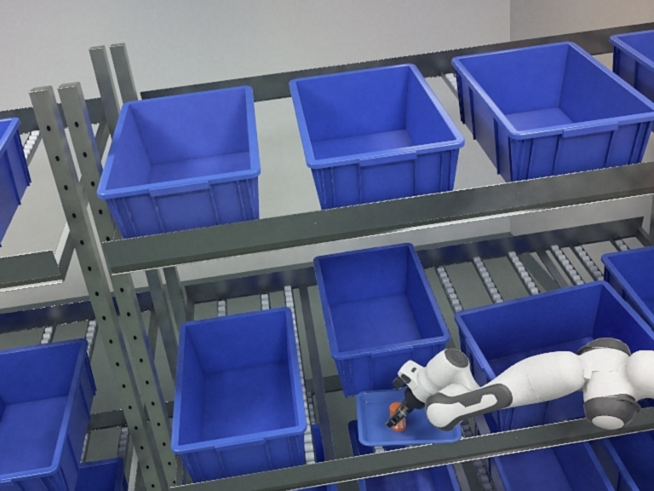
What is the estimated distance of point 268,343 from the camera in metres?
2.318

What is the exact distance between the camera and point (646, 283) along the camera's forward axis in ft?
7.910

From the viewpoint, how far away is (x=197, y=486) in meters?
1.918

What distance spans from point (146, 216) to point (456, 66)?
971 mm

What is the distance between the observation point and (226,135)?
201.2cm

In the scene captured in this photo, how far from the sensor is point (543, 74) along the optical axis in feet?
6.685

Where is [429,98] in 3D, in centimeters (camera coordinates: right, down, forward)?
(26.8, -38.4, 178.1)

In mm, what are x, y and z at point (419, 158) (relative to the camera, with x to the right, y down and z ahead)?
(216, -202, 1593)

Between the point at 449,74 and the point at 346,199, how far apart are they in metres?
0.980

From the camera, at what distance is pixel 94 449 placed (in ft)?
10.809

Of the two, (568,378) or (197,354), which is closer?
(568,378)

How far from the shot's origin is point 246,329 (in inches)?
89.67

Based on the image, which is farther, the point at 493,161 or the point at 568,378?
the point at 493,161

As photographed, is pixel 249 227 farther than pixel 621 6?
No

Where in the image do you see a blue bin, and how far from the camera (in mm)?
[375,305], 2559 mm

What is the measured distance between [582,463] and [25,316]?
212.2cm

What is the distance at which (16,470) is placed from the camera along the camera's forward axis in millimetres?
2086

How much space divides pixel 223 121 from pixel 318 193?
1.710ft
